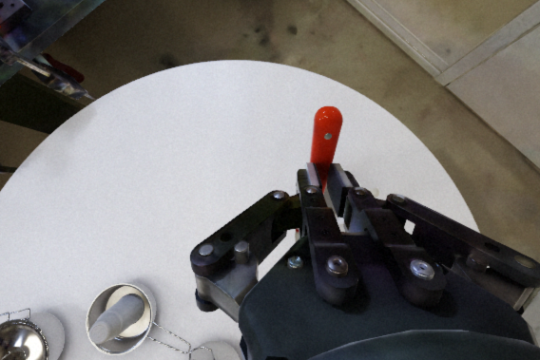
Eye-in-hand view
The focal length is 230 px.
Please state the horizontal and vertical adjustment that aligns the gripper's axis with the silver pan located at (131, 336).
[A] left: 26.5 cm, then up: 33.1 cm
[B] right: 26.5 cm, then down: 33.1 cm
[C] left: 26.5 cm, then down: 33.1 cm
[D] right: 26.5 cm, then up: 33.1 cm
C
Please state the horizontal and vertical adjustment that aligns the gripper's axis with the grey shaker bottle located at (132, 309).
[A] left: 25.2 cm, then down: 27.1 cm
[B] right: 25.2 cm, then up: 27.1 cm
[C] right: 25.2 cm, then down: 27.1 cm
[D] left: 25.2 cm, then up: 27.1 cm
A
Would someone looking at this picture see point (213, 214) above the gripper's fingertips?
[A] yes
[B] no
B
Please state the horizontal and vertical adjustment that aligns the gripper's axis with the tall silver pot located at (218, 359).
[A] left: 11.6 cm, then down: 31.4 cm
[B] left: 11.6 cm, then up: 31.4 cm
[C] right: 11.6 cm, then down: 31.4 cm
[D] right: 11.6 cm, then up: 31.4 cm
A
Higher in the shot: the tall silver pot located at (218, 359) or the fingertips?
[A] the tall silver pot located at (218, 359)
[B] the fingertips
B
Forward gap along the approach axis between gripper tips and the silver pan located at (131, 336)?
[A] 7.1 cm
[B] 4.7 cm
A
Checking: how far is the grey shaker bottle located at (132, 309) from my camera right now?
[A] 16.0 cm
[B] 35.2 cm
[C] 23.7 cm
B
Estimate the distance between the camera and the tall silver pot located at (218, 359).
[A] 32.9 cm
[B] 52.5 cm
A
